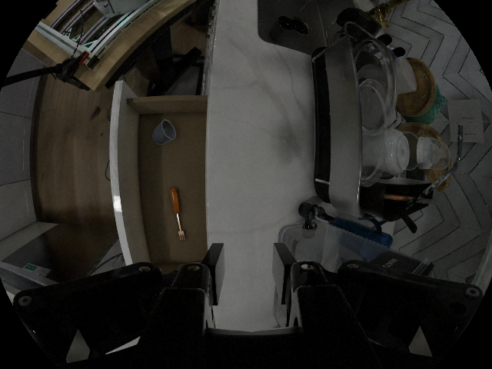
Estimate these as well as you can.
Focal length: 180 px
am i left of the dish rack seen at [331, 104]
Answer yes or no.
yes
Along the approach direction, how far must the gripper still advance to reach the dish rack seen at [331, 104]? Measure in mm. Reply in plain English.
The forward offset of the dish rack seen at [331, 104] from the gripper's fingertips along the approach axis is 145 millimetres.
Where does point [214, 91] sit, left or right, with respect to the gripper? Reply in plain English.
Point [214, 91] is positioned to the gripper's left.
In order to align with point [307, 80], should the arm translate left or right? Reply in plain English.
Point [307, 80] lies to the gripper's right.
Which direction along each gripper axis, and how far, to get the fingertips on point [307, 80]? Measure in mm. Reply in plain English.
In the end effector's own frame, reaching point [307, 80] takes a move of 126 millimetres to the right, 265 millimetres up and 202 millimetres forward.
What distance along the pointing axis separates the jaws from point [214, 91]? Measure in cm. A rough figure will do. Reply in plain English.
Only counting the approach direction, point [214, 91] is forward of the fingertip plane by 16 centimetres.
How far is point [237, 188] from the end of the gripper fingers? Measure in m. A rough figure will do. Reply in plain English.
Right now, point [237, 188] is 0.20 metres from the gripper tips.
